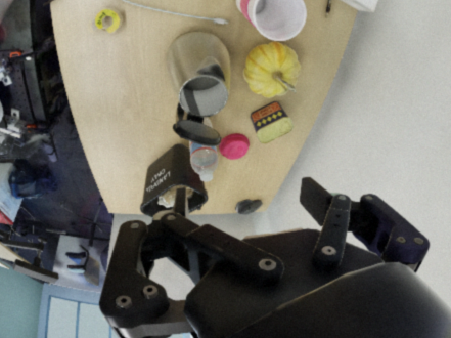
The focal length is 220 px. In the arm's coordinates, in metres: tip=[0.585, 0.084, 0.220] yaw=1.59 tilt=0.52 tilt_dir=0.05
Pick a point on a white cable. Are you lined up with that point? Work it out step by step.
White cable: at (215, 20)
Going straight down, the gripper lands at: (210, 70)
Offset right in the image ≈ 0.031 m
Offset up in the image ≈ 0.044 m
Image right, in the arm's axes = (cos(yaw), sin(yaw)) = (cos(1.59), sin(1.59)) = (-0.019, 1.000)
Image up, in the arm's axes = (-sin(yaw), cos(yaw)) = (-1.000, -0.019)
Move = offset right × image right + offset up × image up = 0.031 × (-0.019, 1.000) + 0.044 × (-1.000, -0.019) = (-0.045, 0.030) m
New position = tip + move = (0.585, 0.084) + (-0.045, 0.030) = (0.540, 0.114) m
Length of the move = √((-0.045)² + 0.030²) = 0.054 m
Lined up (within 0.02 m)? 0.054 ≥ 0.02, so no
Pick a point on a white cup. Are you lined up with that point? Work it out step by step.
White cup: at (274, 17)
Going straight down, the gripper lands at: (210, 70)
Offset right in the image ≈ 0.136 m
Offset up in the image ≈ 0.066 m
Image right, in the arm's axes = (cos(yaw), sin(yaw)) = (cos(1.59), sin(1.59)) = (-0.019, 1.000)
Image up, in the arm's axes = (-sin(yaw), cos(yaw)) = (-1.000, -0.019)
Move = offset right × image right + offset up × image up = 0.136 × (-0.019, 1.000) + 0.066 × (-1.000, -0.019) = (-0.069, 0.135) m
New position = tip + move = (0.585, 0.084) + (-0.069, 0.135) = (0.516, 0.219) m
Length of the move = √((-0.069)² + 0.135²) = 0.152 m
Lined up (within 0.02 m)? 0.152 ≥ 0.02, so no
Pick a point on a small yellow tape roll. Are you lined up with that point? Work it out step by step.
Small yellow tape roll: at (100, 22)
Going straight down, the gripper lands at: (210, 70)
Offset right in the image ≈ -0.208 m
Offset up in the image ≈ 0.077 m
Image right, in the arm's axes = (cos(yaw), sin(yaw)) = (cos(1.59), sin(1.59)) = (-0.019, 1.000)
Image up, in the arm's axes = (-sin(yaw), cos(yaw)) = (-1.000, -0.019)
Move = offset right × image right + offset up × image up = -0.208 × (-0.019, 1.000) + 0.077 × (-1.000, -0.019) = (-0.073, -0.209) m
New position = tip + move = (0.585, 0.084) + (-0.073, -0.209) = (0.512, -0.125) m
Length of the move = √((-0.073)² + (-0.209)²) = 0.221 m
Lined up (within 0.02 m)? 0.221 ≥ 0.02, so no
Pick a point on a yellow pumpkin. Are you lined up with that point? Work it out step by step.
Yellow pumpkin: at (267, 65)
Going straight down, the gripper lands at: (210, 70)
Offset right in the image ≈ 0.136 m
Offset up in the image ≈ -0.043 m (measured parallel to the ground, though from here the point appears above the landing spot)
Image right, in the arm's axes = (cos(yaw), sin(yaw)) = (cos(1.59), sin(1.59)) = (-0.019, 1.000)
Image up, in the arm's axes = (-sin(yaw), cos(yaw)) = (-1.000, -0.019)
Move = offset right × image right + offset up × image up = 0.136 × (-0.019, 1.000) + (-0.043) × (-1.000, -0.019) = (0.040, 0.137) m
New position = tip + move = (0.585, 0.084) + (0.040, 0.137) = (0.625, 0.221) m
Length of the move = √(0.040² + 0.137²) = 0.143 m
Lined up (within 0.02 m)? 0.143 ≥ 0.02, so no
